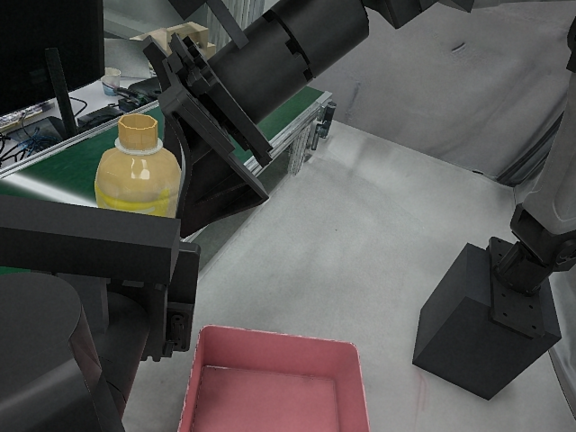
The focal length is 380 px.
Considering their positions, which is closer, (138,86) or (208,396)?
(208,396)

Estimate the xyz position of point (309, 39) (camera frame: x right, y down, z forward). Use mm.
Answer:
(14, -116, 248)

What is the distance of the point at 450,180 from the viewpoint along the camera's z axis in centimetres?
127.4

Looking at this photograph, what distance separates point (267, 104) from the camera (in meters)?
0.267

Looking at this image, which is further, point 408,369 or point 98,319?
point 408,369

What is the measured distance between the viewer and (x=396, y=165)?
4.196 feet

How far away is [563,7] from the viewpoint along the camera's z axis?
40.67 inches

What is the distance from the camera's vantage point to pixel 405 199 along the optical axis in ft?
3.684

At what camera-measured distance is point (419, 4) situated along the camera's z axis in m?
0.234

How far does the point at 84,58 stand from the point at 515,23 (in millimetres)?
1278

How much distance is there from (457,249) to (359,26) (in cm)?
85.9

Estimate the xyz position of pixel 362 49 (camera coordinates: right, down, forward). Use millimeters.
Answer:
(258, -580, 1309)

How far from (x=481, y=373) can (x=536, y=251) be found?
249mm

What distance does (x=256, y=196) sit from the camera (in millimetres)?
281

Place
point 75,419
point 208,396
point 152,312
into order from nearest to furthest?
point 75,419 < point 152,312 < point 208,396

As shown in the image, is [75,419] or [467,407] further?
[467,407]

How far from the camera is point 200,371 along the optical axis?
593mm

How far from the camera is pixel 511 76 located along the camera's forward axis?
1168 mm

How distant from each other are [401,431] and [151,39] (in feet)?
2.068

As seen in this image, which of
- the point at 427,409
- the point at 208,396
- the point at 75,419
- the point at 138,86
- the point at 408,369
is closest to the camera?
the point at 75,419

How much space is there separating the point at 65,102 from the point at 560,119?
1.471m

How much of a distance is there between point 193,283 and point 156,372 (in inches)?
15.44

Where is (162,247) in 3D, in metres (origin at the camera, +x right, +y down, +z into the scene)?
(-0.061, 0.016, 0.183)
